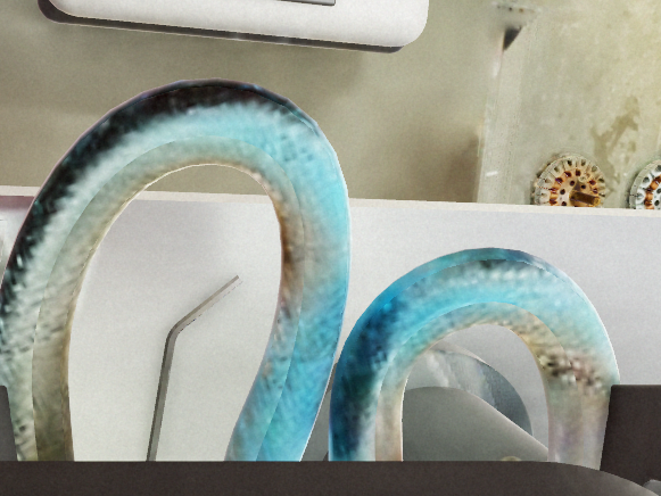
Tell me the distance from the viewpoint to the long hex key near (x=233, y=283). Around 315 millimeters.
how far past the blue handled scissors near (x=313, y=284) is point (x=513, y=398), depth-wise Around 265 millimeters.
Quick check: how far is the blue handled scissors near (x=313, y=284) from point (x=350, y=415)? Around 18 millimeters.
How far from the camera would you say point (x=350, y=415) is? Around 93 millimeters.
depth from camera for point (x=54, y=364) Around 91 millimeters.
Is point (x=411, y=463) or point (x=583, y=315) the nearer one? Point (x=411, y=463).
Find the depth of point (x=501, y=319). Around 89 millimeters.
